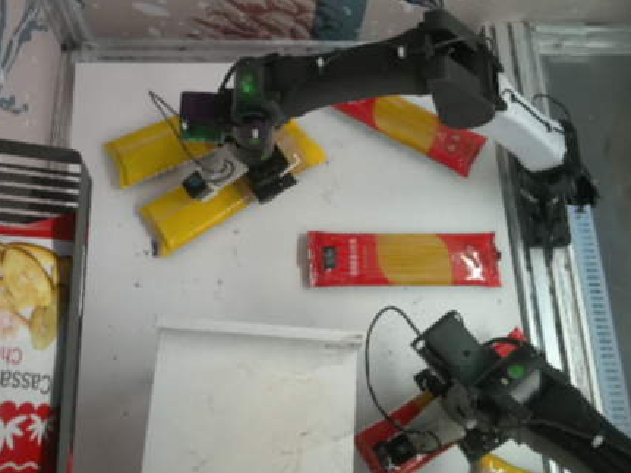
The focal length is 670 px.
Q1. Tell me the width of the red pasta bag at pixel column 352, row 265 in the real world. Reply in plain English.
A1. 81 millimeters or so.

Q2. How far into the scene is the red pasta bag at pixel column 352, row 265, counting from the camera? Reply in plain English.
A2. I'd estimate 1012 millimeters.

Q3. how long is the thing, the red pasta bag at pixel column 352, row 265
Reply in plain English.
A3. It's about 299 millimeters long.

